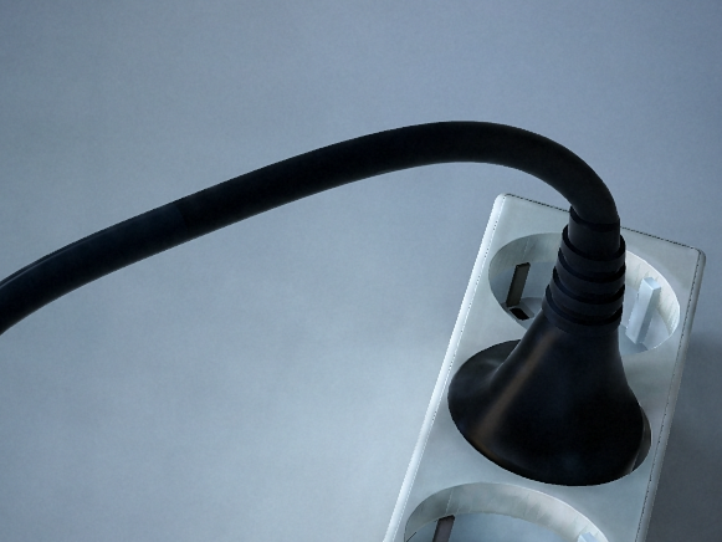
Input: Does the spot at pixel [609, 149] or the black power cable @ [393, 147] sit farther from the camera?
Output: Farther: the spot at pixel [609, 149]
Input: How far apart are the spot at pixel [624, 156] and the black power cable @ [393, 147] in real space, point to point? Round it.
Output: Just about 23 centimetres.
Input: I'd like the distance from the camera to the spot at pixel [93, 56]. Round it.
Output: Estimated at 72 centimetres.
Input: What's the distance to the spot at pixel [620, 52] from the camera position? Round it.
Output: It's roughly 77 centimetres from the lens.
